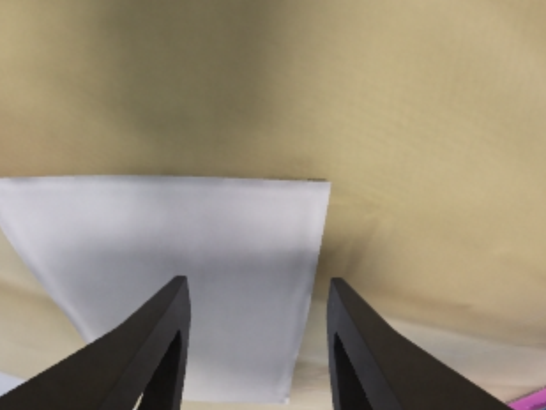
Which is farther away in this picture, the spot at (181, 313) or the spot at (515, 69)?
the spot at (181, 313)
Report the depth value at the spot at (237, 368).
7.3 in
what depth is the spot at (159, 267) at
4.8 in
